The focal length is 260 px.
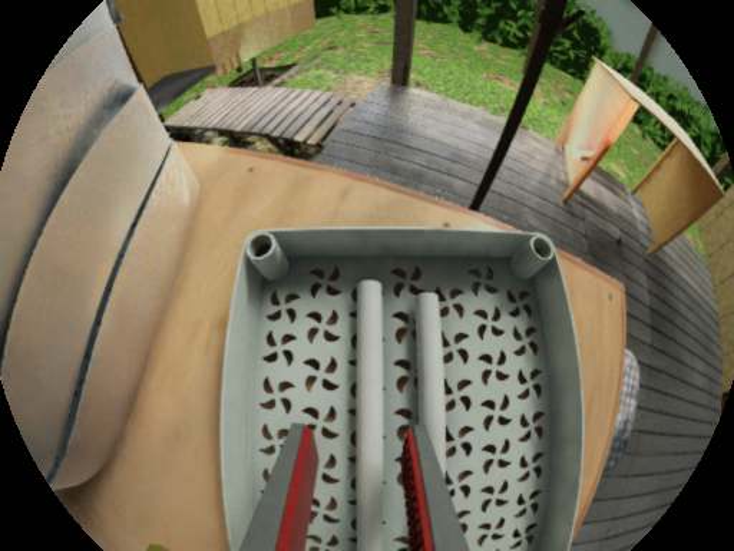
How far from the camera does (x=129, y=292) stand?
0.338 feet

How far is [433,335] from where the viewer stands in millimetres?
116

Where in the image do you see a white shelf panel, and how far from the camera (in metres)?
(286, 253), 0.143 metres

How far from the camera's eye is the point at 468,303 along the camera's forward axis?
5.29 inches

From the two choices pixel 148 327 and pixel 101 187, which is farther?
pixel 148 327

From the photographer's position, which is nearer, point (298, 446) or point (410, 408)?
point (298, 446)

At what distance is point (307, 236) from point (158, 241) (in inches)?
3.88

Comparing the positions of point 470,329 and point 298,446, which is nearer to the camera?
point 298,446

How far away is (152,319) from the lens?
124mm

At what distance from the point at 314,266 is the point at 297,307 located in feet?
0.083

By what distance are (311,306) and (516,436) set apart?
13.1 cm

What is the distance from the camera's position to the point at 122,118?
2.99 inches

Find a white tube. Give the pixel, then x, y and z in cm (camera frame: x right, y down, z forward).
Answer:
[373,339], at (0.3, 2.9, 11.6)

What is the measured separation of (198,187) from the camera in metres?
0.175

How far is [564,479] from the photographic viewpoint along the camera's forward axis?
0.262 ft

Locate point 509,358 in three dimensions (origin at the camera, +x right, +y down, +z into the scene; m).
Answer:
(0.076, 0.044, 0.121)

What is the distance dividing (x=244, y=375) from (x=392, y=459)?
0.082 m

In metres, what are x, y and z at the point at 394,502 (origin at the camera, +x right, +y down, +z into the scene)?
(0.013, 0.109, 0.093)

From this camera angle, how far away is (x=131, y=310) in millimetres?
105
